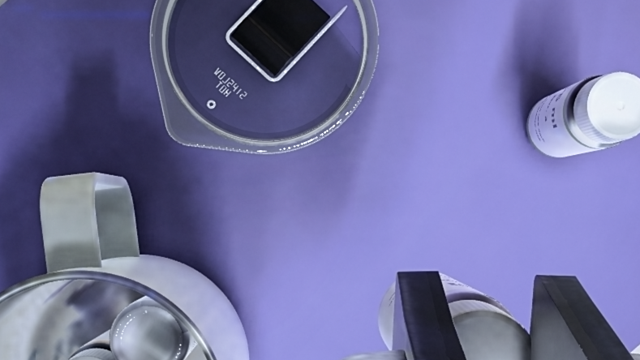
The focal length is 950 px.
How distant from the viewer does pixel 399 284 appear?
158 millimetres

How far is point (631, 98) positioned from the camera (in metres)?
0.295

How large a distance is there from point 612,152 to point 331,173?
110 millimetres

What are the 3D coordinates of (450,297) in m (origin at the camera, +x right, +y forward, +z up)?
(0.025, 0.183, -0.023)

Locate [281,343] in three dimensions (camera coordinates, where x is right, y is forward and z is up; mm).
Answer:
(-15, 369, -64)

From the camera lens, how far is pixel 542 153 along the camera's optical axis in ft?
1.221

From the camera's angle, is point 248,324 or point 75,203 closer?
point 75,203

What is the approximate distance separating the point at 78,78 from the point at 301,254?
0.109 metres

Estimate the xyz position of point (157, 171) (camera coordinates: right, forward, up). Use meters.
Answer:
(-0.063, 0.370, 0.003)

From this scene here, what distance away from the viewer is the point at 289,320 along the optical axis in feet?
1.210

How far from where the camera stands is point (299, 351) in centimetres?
36.9

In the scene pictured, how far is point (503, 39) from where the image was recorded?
0.373 metres

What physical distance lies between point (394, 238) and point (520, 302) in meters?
0.055

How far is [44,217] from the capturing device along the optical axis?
28.4 centimetres

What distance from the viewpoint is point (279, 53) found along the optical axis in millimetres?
362

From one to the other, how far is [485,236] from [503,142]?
3.7 cm

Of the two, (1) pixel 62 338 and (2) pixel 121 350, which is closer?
(2) pixel 121 350

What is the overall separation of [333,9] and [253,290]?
11.4cm

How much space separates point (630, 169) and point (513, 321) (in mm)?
225

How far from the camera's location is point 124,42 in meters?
0.371
